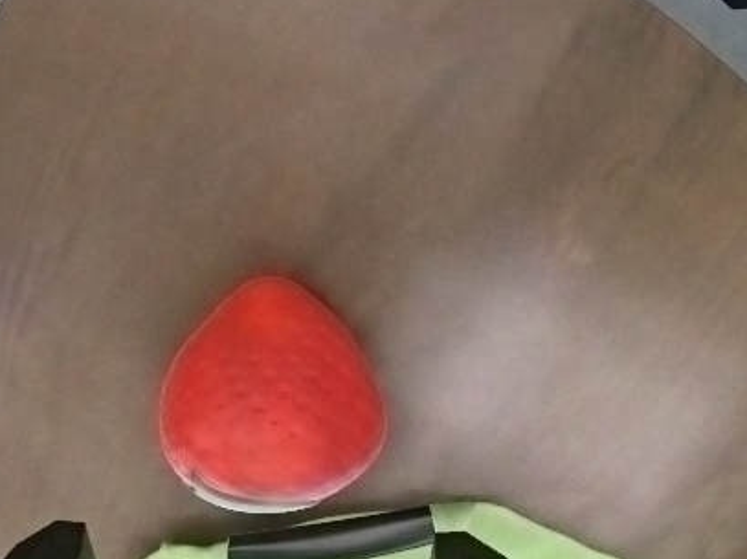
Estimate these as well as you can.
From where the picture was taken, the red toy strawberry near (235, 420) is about 4.1 inches away.
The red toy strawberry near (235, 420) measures 1.7 inches across.
